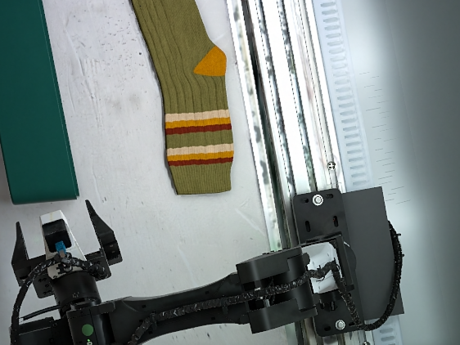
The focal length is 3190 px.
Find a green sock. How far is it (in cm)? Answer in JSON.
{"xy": [202, 94], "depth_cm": 443.4}
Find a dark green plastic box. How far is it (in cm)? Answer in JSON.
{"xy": [28, 79], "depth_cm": 419.2}
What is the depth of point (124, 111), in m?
4.43
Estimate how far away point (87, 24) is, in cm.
443.1
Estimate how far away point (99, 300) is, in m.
4.07
